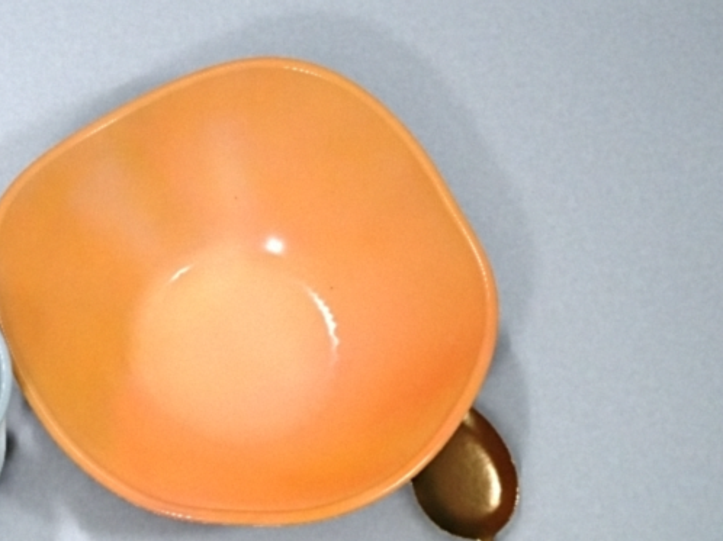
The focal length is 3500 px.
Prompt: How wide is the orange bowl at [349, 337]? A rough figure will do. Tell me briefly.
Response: 19 cm

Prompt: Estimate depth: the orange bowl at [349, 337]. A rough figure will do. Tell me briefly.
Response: Approximately 146 cm.

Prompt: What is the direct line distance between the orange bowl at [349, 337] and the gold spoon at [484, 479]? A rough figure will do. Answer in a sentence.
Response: My estimate is 8 cm.

